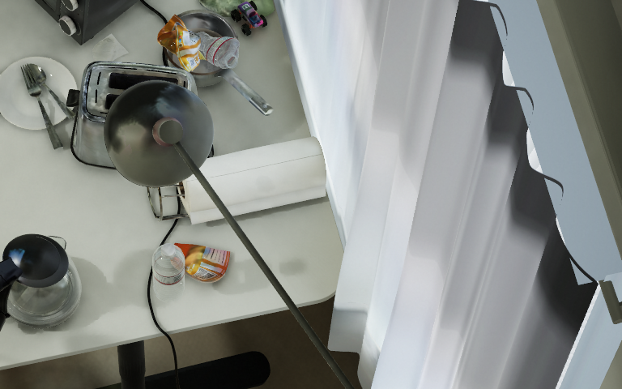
Along the camera's viewing axis, the floor lamp at (155, 115) is 3.92 meters out.
The silver spoon at (39, 72) appears at a camera distance of 4.64 meters.
Measured from the camera, the closer of pixel (50, 364) and the black glass kettle at (44, 272) is the black glass kettle at (44, 272).
The toy truck at (249, 14) lies at roughly 4.68 meters from the camera.
